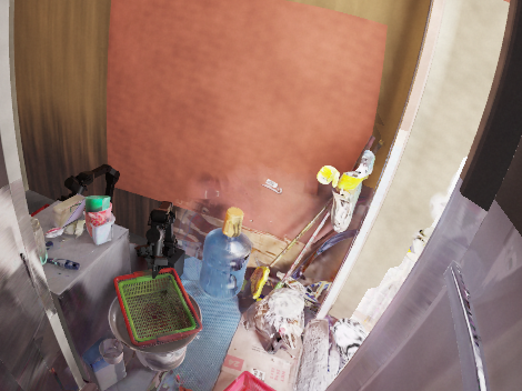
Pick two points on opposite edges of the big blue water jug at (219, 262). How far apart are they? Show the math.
Actual size ≈ 24.1 cm
Endpoints: (202, 259), (245, 268)
Apparent size = √((245 − 202)² + (268 − 259)²) = 44 px
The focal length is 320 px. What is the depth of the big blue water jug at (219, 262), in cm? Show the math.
Distance from the camera = focal length × actual size ÷ apparent size = 320 × 24.1 ÷ 44 = 175.3 cm
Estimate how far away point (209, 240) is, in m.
1.696
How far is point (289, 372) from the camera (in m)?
1.458
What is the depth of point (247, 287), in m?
1.873
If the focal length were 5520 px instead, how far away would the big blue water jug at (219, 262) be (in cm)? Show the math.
Distance from the camera = focal length × actual size ÷ apparent size = 5520 × 24.1 ÷ 44 = 3023.5 cm
